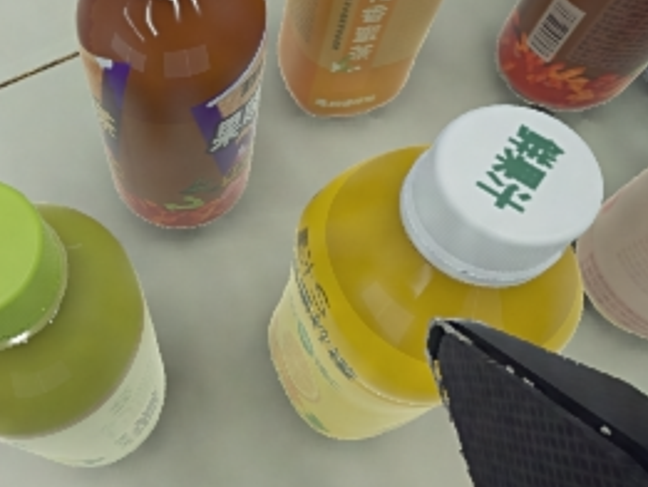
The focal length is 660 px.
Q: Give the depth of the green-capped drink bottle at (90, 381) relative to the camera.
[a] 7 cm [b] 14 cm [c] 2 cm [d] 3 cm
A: [b] 14 cm
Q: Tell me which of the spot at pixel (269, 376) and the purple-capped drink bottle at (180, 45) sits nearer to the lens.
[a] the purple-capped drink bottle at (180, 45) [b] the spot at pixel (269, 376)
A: [a] the purple-capped drink bottle at (180, 45)
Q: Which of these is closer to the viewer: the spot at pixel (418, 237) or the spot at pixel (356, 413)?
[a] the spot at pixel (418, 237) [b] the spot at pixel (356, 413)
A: [a] the spot at pixel (418, 237)
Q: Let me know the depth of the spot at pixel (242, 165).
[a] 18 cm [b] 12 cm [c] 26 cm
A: [c] 26 cm
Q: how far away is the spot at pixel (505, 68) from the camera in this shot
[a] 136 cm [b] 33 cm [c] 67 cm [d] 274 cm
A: [b] 33 cm
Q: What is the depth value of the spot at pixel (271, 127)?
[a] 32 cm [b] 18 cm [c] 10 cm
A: [a] 32 cm
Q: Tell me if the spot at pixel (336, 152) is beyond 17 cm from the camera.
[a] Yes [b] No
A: [a] Yes
